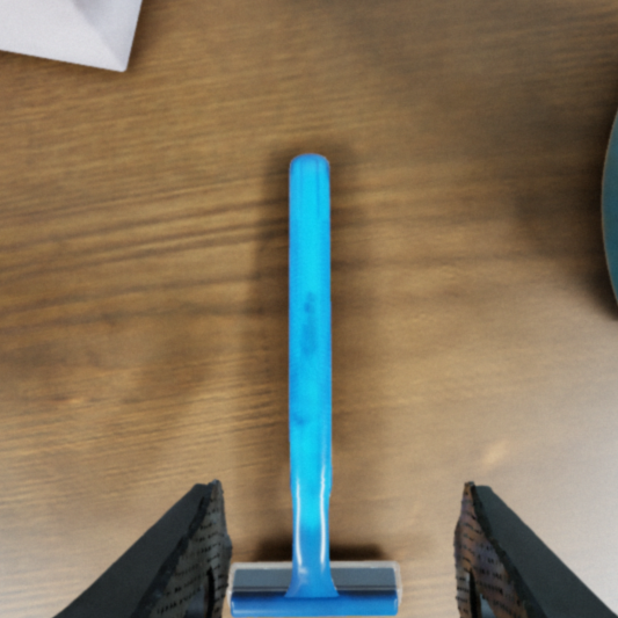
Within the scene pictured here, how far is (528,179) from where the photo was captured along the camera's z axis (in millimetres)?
156

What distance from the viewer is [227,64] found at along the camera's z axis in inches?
6.29

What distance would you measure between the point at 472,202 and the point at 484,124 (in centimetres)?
2.2

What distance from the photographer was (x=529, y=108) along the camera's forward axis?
0.515 feet

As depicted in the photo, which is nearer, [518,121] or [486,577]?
[486,577]

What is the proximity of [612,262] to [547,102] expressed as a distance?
0.155 feet

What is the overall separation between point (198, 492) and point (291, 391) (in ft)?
0.179

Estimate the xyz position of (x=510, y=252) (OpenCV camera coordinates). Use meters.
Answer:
(0.054, -0.015, 0.155)

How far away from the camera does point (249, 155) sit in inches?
6.24

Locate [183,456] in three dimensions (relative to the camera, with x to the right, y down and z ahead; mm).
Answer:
(-32, 38, 155)

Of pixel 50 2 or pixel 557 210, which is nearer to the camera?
pixel 50 2

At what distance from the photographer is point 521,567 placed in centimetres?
6.4

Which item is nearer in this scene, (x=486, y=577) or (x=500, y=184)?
(x=486, y=577)

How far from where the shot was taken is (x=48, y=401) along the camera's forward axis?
0.515ft

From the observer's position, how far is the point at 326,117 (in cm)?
15.8

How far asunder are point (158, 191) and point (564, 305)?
112 millimetres

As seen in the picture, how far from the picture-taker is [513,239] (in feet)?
0.510
